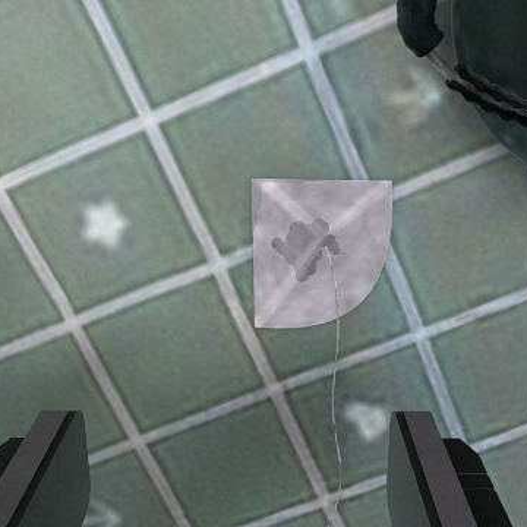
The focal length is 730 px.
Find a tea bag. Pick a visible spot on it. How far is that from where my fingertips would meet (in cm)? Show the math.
Where the fingertips would meet: at (237, 459), depth ≈ 13.8 cm
Tea bag: at (289, 277), depth ≈ 21.2 cm
Ahead = object depth - fingertip depth = 21.2 - 13.8 = 7.4 cm
Right of the fingertips ≈ 1.1 cm
Down from the fingertips ≈ -3.3 cm
Total distance = sqrt(ahead^2 + right^2 + down^2) = sqrt(7.4^2 + 1.1^2 + (-3.3)^2) = 8.2 cm
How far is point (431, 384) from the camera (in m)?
0.238
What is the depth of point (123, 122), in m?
0.209
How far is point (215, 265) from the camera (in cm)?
22.4
